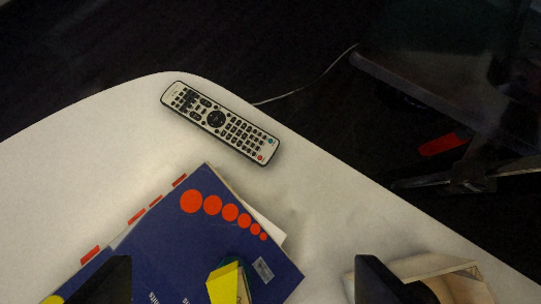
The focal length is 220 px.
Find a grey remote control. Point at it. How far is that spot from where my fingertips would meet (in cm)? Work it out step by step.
Where the fingertips would meet: at (243, 257), depth ≈ 9.8 cm
Grey remote control: at (260, 151), depth ≈ 32.7 cm
Forward = object depth - fingertip depth = 32.7 - 9.8 = 22.9 cm
Right of the fingertips ≈ 2.6 cm
Down from the fingertips ≈ -2.3 cm
Total distance = √(forward² + right² + down²) = √(22.9² + 2.6² + (-2.3)²) = 23.2 cm
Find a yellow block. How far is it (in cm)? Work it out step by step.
Pixel: (223, 296)
Edges: (209, 297), (236, 297)
Span in the image = 236 - 209 = 27 px
Actual span ≈ 2.0 cm
Depth = focal length × actual span / span in the image = 220 × 2.0 / 27 = 16.3 cm
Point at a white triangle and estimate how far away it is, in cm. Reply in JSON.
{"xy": [268, 224], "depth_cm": 27.3}
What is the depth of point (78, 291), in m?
0.064
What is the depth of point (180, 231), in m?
0.268
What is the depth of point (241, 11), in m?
1.479
